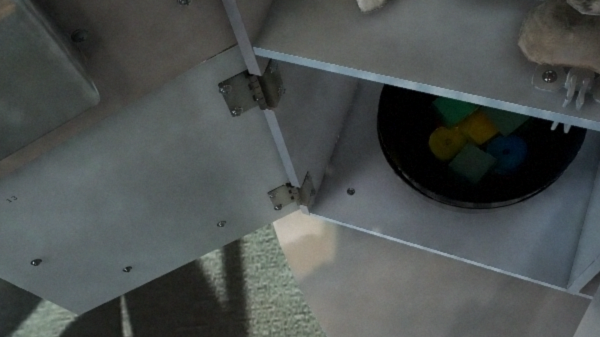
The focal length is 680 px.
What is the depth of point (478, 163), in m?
0.60
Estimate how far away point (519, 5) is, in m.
0.38
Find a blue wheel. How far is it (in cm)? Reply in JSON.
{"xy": [513, 163], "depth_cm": 60.4}
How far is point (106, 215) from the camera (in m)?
0.53
